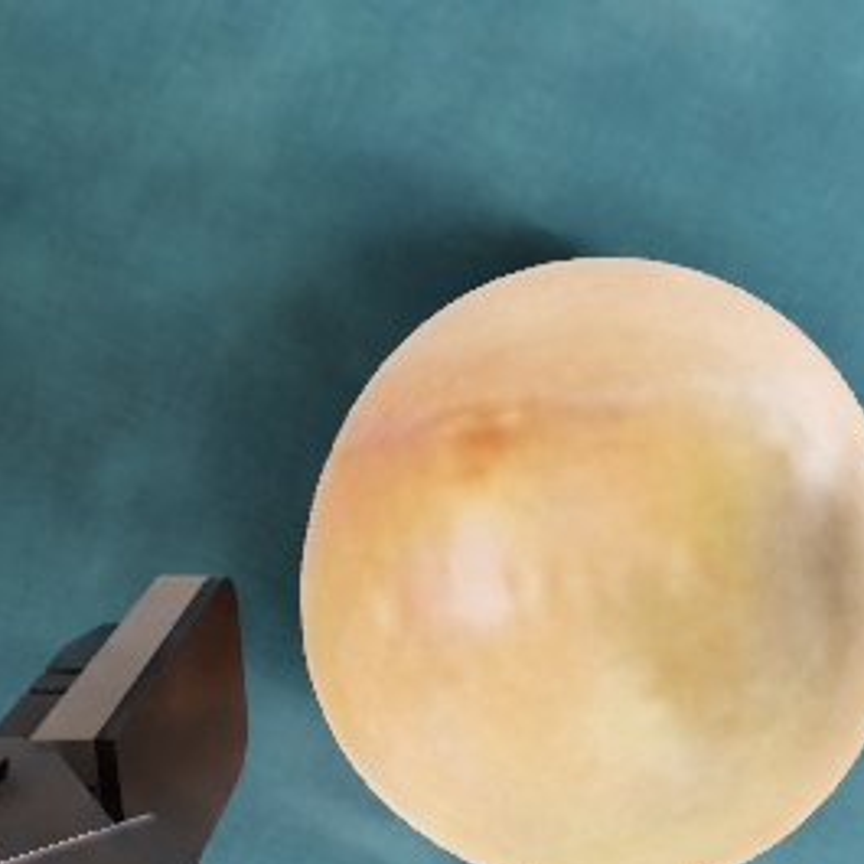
| lateral gap from the fingertips to the surface at x=34, y=37 | Left 7.8 cm |
| Gripper-view vertical move to the surface at x=34, y=37 | Up |
| forward distance from fingertips along the tool axis to the surface at x=34, y=37 | 6.0 cm |
